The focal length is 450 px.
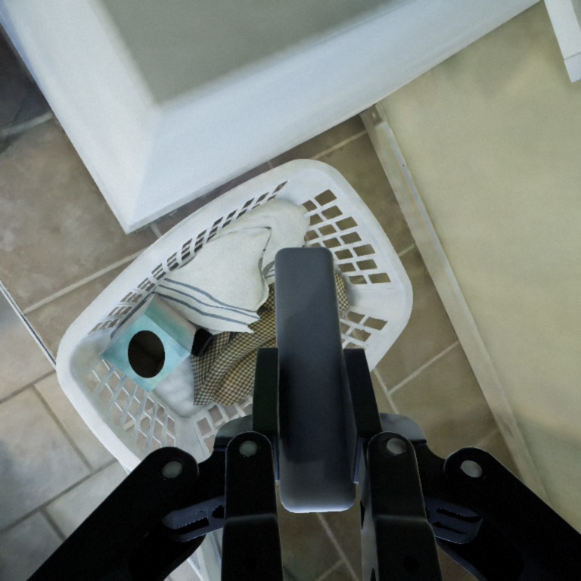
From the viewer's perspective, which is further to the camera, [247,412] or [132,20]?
[247,412]

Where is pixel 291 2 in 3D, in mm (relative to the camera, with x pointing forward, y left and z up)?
(199, -1, 127)

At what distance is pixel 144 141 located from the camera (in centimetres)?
23.0

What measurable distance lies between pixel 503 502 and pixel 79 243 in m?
0.944

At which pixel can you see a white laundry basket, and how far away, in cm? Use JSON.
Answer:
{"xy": [308, 175], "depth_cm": 82.7}

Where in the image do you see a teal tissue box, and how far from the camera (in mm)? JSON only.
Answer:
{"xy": [163, 340], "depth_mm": 823}

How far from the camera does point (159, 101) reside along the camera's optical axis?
0.183 m

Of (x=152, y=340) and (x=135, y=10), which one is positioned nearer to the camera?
(x=135, y=10)

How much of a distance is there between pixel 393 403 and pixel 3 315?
105.9 cm

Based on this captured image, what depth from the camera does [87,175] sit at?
90.3 centimetres

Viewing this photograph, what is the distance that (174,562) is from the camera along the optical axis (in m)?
0.111

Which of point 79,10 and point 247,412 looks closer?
point 79,10

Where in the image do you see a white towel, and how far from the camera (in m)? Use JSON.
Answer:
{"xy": [203, 284], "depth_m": 0.891}

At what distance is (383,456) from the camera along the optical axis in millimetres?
110

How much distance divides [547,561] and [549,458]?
1.326 metres

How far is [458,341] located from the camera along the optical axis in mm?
1245

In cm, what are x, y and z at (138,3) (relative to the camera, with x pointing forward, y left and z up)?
(17.8, 6.0, 11.3)

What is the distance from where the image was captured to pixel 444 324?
122.6 centimetres

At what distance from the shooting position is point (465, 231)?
1.011 m

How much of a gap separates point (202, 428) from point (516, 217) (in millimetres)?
788
